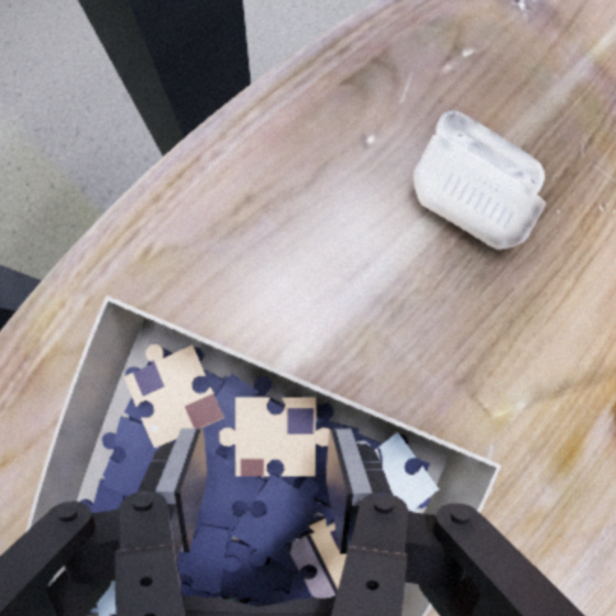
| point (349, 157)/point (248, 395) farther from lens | point (349, 157) |
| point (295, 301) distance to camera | 7.8 inches |
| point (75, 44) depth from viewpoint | 45.3 inches |
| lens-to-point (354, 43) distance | 8.7 inches |
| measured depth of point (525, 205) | 7.2 inches |
